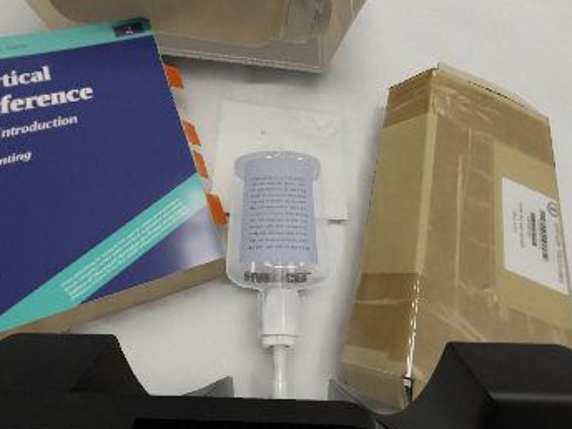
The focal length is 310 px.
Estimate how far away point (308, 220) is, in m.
0.215
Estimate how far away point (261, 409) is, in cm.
3.7
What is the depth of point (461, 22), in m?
0.408
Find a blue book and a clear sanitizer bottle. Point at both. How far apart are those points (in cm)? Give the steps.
Blue book: pixel (93, 170), depth ≈ 21.4 cm
Clear sanitizer bottle: pixel (283, 236), depth ≈ 20.6 cm
Offset in the image plane ≈ 13.9 cm
Depth offset = 21.4 - 20.6 = 0.8 cm
Total distance = √(offset in the image plane² + depth offset²) = √(13.9² + 0.8²) = 13.9 cm
